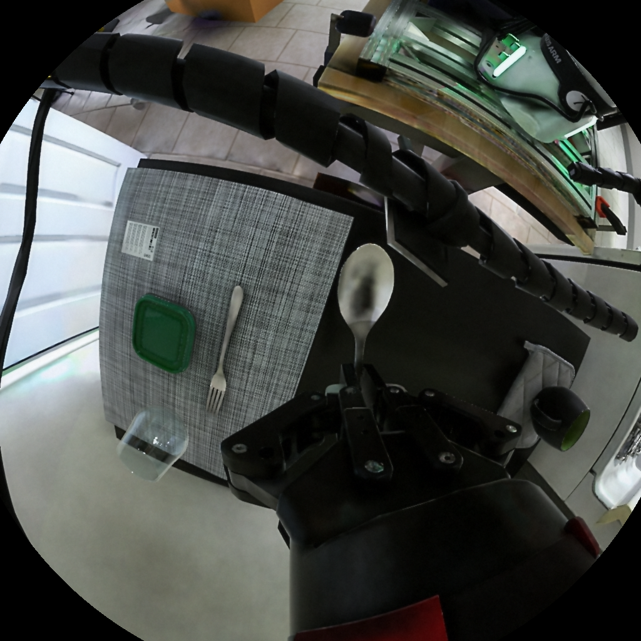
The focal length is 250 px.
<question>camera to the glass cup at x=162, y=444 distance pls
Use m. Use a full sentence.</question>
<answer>The glass cup at x=162, y=444 has a depth from the camera of 0.251 m.</answer>
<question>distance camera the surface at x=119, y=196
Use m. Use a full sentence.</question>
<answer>Looking through the camera, the surface at x=119, y=196 is about 0.248 m away.</answer>
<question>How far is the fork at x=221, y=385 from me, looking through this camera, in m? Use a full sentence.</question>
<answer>From the look of it, the fork at x=221, y=385 is 0.315 m from the camera.</answer>
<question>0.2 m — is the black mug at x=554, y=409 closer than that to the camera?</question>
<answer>No.</answer>
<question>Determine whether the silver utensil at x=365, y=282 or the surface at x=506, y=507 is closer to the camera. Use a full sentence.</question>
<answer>Between the silver utensil at x=365, y=282 and the surface at x=506, y=507, the lens is nearest to the surface at x=506, y=507.</answer>
